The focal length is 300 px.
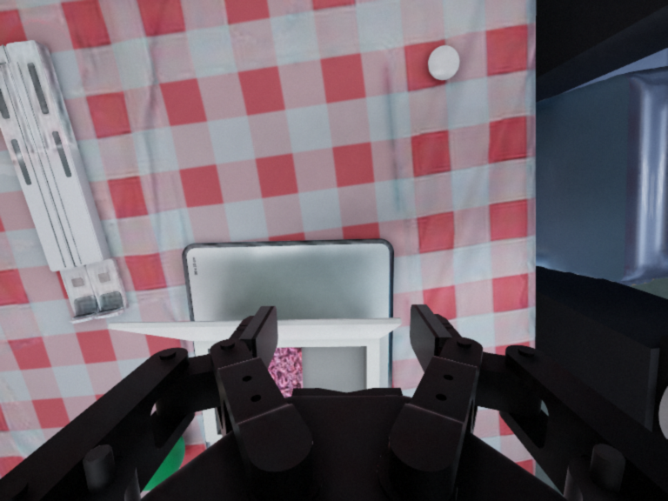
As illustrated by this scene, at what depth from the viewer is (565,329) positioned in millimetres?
488

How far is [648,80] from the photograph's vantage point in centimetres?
33.8

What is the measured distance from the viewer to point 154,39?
290 millimetres

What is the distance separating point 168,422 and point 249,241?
24.2 cm

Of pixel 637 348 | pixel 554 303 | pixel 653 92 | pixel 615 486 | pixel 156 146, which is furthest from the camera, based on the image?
pixel 554 303

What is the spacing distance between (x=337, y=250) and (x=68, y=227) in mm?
282

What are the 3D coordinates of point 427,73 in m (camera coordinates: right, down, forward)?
(0.091, -0.172, 0.293)

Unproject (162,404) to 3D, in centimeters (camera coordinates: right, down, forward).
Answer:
(-5.6, 5.0, 9.9)

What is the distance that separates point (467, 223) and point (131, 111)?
1.195ft

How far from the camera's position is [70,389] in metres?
0.37

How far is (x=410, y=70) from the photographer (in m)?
0.29

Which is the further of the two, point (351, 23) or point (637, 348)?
point (637, 348)

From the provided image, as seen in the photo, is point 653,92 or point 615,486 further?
point 653,92

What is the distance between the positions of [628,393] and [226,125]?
0.58 metres

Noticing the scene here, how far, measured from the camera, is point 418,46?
28.9 cm

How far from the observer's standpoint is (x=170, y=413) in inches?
3.92

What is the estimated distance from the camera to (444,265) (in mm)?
331
